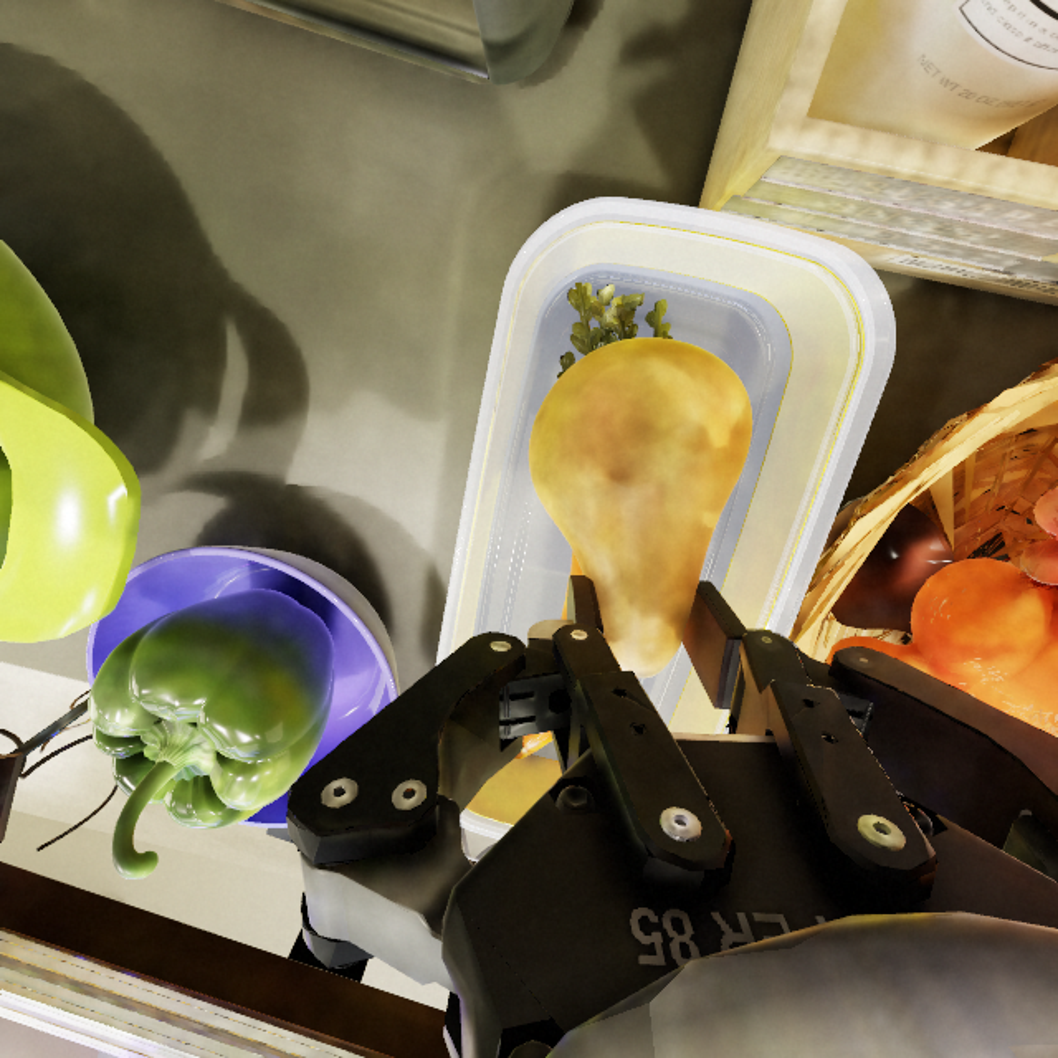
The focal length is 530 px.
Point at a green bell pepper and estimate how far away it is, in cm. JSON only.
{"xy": [184, 681], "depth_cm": 17.5}
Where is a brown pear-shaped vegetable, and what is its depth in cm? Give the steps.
Location: (640, 518)
Endpoints: (529, 463), (715, 528)
Apparent size = √((715 − 529)² + (528 − 463)²) = 197 px
Physical size ≈ 5.8 cm
Depth = focal length × physical size / apparent size = 530 × 5.8 / 197 = 15.6 cm
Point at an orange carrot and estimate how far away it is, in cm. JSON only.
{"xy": [577, 296], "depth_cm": 18.3}
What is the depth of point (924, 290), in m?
0.205
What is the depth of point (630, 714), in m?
0.088
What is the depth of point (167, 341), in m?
0.234
